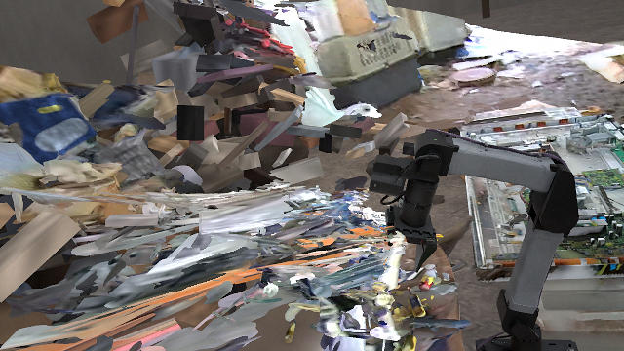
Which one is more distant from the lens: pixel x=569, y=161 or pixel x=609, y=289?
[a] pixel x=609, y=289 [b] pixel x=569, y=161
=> [b]
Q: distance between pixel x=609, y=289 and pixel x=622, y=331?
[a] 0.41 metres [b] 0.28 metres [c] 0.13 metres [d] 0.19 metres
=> [c]
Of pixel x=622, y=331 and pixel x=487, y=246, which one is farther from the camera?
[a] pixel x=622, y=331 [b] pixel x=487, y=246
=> [b]
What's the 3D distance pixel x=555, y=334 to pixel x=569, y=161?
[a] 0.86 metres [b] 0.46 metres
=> [a]
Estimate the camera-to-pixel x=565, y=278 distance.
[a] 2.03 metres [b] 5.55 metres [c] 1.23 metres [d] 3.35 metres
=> [c]
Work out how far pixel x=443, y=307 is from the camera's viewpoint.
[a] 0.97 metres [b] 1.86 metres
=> [a]
